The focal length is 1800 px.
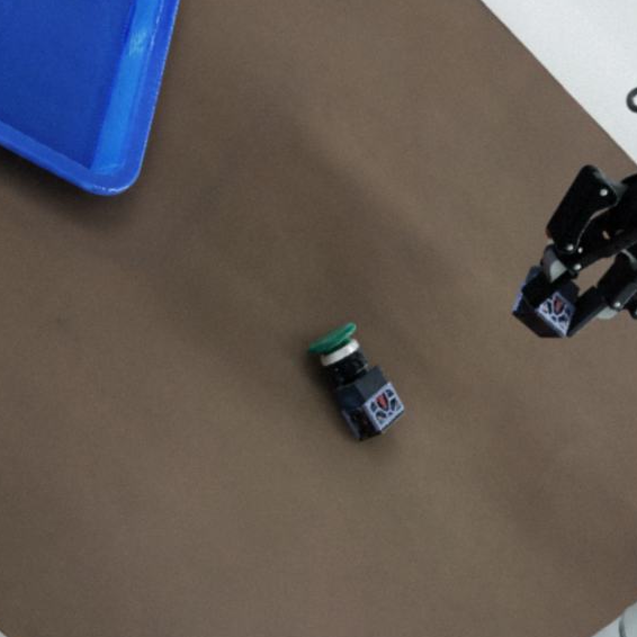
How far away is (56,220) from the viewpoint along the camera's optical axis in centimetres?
121.4

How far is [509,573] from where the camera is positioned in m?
1.35

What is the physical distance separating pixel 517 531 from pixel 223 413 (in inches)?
10.69

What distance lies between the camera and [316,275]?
134.6cm

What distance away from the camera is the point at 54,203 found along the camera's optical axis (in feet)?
4.00

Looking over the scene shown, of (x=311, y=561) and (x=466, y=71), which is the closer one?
(x=311, y=561)

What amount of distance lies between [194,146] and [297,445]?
0.770 feet

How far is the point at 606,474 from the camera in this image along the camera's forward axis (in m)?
1.46

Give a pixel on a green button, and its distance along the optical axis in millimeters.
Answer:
(358, 393), 1287 millimeters

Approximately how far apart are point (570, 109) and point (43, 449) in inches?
27.41

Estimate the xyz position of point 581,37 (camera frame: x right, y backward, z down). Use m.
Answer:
(0.247, -1.693, -0.264)

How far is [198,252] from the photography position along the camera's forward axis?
128.2 centimetres

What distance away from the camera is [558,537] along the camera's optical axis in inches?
54.92

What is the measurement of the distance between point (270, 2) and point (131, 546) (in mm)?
500

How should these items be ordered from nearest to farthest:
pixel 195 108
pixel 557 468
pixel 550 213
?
pixel 195 108 < pixel 557 468 < pixel 550 213

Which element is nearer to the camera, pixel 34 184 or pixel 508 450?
pixel 34 184

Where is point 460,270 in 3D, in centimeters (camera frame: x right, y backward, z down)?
(11.5, -145.0, -3.9)

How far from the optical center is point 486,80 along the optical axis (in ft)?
5.16
